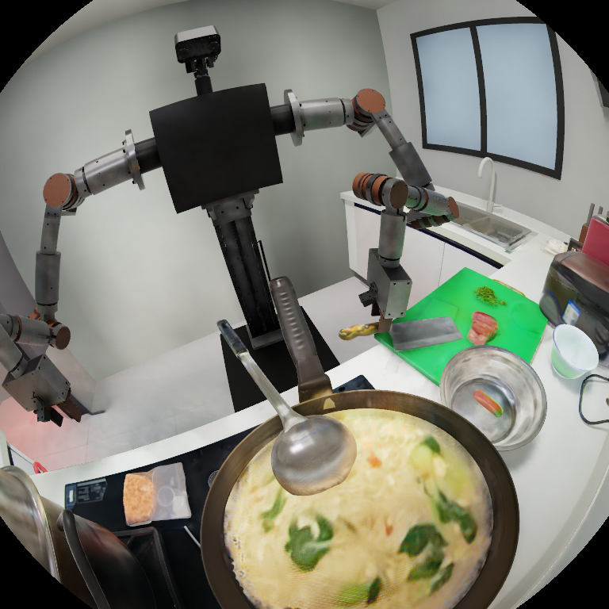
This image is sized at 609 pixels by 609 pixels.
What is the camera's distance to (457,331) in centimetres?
54.0

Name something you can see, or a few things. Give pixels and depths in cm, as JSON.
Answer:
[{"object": "steel ladle", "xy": [322, 454], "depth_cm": 24.5}, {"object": "cleaver", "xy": [419, 328], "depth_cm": 56.8}, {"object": "white bowl", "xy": [580, 357], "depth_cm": 35.3}, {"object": "pan", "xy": [309, 396], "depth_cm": 30.3}]

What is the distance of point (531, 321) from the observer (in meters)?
0.507

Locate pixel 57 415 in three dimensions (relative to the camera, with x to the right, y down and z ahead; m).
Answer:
(-0.526, 0.236, 0.323)

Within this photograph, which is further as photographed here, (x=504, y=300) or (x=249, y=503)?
(x=504, y=300)

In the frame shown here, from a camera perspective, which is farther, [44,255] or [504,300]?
[504,300]

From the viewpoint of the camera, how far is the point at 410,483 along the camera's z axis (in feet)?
0.747

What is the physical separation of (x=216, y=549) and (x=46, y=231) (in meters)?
0.690

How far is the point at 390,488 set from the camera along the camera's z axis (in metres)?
0.231

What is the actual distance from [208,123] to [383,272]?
518 millimetres

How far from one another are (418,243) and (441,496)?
133.5 cm

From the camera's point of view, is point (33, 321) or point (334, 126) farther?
point (334, 126)

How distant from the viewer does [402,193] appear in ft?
1.300

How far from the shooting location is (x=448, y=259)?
3.774ft

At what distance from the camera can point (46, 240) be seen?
14.31 inches

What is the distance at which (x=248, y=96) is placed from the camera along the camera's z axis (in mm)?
455

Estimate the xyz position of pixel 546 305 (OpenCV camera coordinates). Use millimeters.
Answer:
(683, 3, 490)

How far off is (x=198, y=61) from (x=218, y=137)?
0.825 feet
